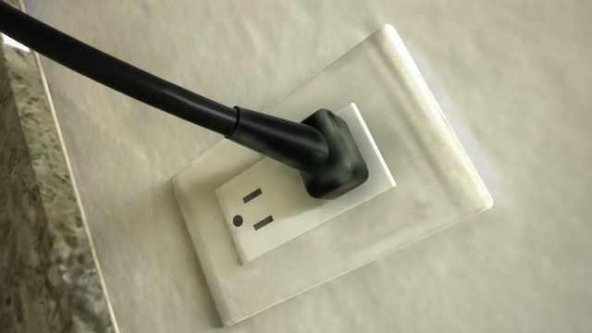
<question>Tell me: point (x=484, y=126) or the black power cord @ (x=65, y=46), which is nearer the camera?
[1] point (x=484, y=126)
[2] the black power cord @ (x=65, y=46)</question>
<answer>2</answer>
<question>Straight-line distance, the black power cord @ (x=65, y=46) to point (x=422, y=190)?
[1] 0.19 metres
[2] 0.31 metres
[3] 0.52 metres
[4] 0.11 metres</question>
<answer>4</answer>
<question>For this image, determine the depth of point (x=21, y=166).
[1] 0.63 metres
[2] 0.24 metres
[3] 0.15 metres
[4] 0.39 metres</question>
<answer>2</answer>
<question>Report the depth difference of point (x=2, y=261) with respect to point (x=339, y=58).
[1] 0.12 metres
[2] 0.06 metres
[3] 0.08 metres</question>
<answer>3</answer>
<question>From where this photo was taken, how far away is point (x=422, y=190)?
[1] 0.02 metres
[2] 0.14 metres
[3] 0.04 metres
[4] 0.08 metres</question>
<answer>2</answer>
